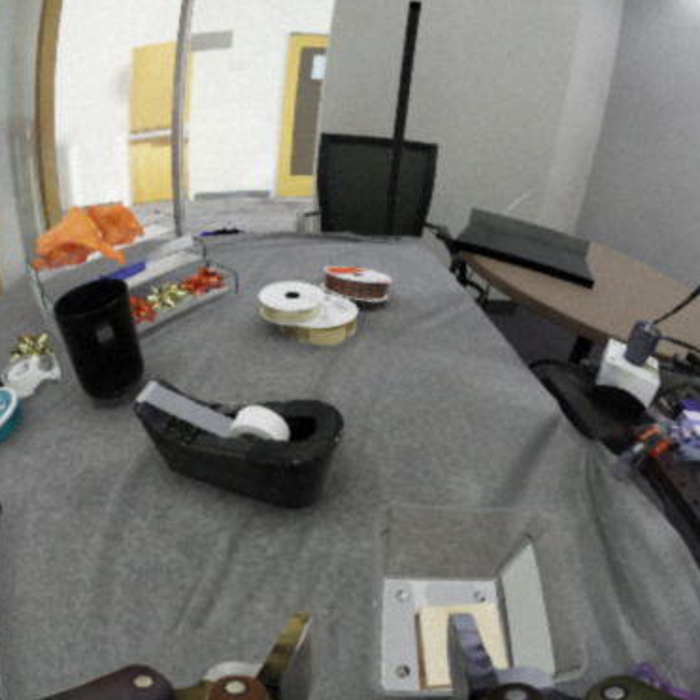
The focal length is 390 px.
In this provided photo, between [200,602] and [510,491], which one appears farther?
[510,491]

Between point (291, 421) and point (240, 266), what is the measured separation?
456mm

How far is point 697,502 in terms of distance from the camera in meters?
0.242

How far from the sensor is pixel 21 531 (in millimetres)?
214

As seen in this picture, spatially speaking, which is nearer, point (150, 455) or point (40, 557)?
point (40, 557)

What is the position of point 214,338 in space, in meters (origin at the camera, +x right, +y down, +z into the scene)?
(-0.167, -0.015, 0.456)

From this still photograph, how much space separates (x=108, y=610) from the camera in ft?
0.598

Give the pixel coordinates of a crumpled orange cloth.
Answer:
(112, 221)

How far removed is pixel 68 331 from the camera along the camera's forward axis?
0.291 meters

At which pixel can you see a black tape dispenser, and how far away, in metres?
(283, 472), 0.238 metres

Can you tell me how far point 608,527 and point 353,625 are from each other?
22.2 centimetres

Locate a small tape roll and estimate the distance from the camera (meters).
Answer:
(31, 370), 0.348 meters

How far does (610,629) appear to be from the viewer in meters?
0.174

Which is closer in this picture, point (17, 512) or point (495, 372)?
point (17, 512)

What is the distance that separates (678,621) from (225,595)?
12.65 inches

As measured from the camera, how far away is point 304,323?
1.495 feet

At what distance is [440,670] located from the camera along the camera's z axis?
15.1 cm

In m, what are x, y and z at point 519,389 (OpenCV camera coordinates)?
(0.192, 0.044, 0.408)

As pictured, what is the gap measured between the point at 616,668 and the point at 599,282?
0.932 metres

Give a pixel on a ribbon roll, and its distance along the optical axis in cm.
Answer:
[306,306], 45.1 cm

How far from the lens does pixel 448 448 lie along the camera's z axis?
330 mm
